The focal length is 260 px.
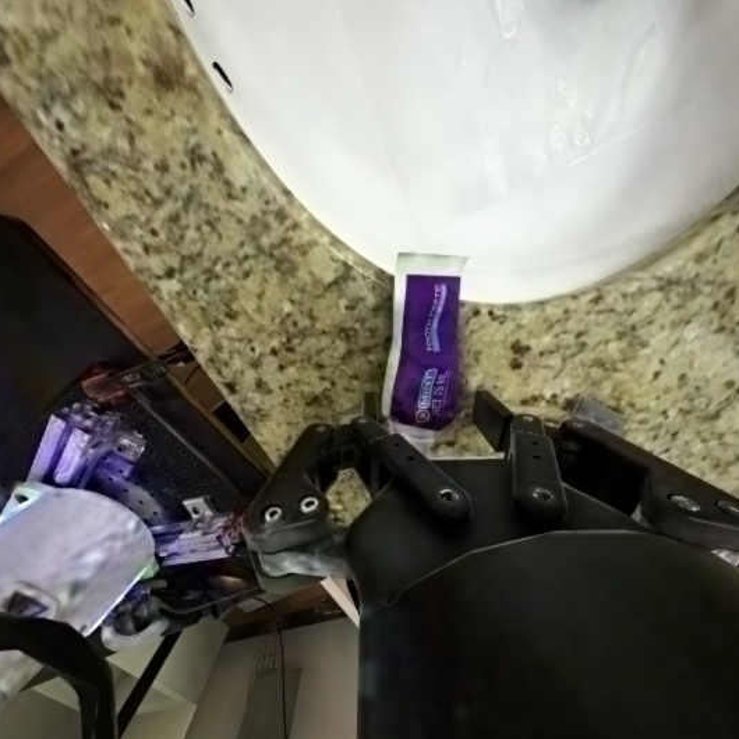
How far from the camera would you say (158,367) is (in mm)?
284

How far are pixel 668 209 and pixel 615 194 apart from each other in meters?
0.048

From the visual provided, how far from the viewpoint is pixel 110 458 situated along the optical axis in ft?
1.098

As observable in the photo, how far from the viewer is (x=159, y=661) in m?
0.399

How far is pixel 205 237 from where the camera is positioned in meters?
0.162

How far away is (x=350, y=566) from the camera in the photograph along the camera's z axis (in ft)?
0.192

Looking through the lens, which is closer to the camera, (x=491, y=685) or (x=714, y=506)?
(x=491, y=685)

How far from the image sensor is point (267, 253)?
0.539 feet

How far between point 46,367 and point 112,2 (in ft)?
1.198

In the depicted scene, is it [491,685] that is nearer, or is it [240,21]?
[491,685]

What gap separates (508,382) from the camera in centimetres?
18.7

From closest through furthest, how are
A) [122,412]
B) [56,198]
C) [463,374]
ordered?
[463,374] < [122,412] < [56,198]

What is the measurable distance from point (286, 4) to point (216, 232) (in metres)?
0.186

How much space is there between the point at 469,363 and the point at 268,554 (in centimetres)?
16.1

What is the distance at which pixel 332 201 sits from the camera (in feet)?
0.724

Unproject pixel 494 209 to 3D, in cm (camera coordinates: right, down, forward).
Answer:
(11.7, -14.5, 27.1)

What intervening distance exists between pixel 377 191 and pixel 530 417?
22.8 centimetres

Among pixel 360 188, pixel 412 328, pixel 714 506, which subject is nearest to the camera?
pixel 714 506

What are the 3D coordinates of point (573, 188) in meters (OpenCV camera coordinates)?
(0.184, -0.157, 0.264)

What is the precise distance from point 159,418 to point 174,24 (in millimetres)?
336

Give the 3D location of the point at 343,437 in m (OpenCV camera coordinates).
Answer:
(-0.012, 0.033, 0.115)

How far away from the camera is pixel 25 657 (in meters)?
0.186
